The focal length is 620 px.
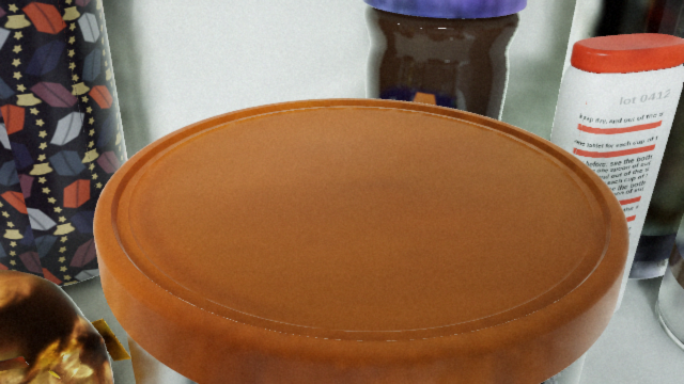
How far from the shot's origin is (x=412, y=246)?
7.9 centimetres

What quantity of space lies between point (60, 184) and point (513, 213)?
0.228m

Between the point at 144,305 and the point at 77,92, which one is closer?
the point at 144,305

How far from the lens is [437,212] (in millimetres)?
87

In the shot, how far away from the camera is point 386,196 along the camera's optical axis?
0.297ft

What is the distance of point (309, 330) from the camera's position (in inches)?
2.53

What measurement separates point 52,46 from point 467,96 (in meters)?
0.164

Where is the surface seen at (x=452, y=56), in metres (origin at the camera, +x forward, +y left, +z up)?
(0.240, -0.043, 0.053)

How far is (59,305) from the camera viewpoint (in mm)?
212

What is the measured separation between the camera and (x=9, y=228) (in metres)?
0.266

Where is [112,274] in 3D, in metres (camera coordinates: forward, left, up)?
(0.073, 0.027, -0.010)

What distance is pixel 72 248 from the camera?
278mm

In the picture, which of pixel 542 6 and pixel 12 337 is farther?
pixel 542 6

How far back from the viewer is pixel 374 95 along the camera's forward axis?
264 mm

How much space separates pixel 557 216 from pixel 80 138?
0.227 metres

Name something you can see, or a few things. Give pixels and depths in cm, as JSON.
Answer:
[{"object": "canister lid", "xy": [381, 197], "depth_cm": 9.0}]

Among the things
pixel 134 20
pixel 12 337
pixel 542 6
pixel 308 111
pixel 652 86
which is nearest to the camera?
pixel 308 111
